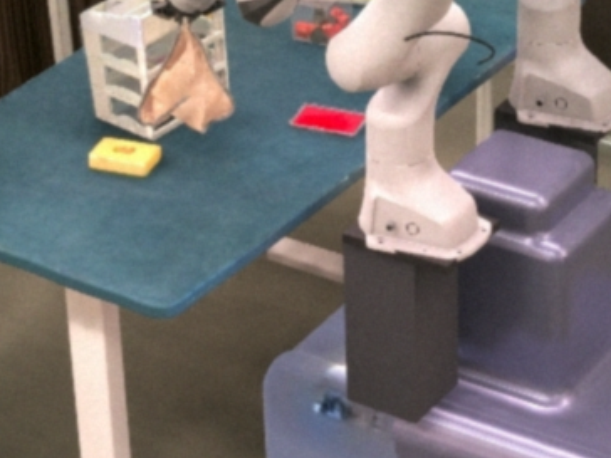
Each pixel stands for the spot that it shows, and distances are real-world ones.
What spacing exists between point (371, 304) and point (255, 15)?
0.538m

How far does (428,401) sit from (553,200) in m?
0.409

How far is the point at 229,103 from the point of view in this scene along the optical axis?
4522 millimetres

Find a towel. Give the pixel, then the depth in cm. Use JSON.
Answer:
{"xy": [177, 84], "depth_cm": 445.5}

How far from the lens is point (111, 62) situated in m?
4.544

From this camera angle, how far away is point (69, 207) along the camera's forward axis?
4.376m

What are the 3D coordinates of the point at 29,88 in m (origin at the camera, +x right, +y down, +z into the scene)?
(-0.513, -0.262, 4.752)

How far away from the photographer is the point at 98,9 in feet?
14.994

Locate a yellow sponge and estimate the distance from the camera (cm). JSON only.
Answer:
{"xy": [113, 160], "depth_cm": 445.3}

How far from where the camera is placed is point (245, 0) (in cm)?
412.7

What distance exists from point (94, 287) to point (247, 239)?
27.9cm

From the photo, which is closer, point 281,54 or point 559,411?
point 559,411

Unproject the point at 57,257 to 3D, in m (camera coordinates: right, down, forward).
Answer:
(-0.410, 0.047, 4.237)

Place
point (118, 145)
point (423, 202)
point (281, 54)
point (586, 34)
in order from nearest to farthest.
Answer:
point (423, 202)
point (118, 145)
point (281, 54)
point (586, 34)

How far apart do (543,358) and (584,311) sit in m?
0.110

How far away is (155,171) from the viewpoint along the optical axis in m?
4.470

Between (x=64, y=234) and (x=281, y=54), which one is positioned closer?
(x=64, y=234)

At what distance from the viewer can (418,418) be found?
172.35 inches

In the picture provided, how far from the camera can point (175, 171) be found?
175.90 inches
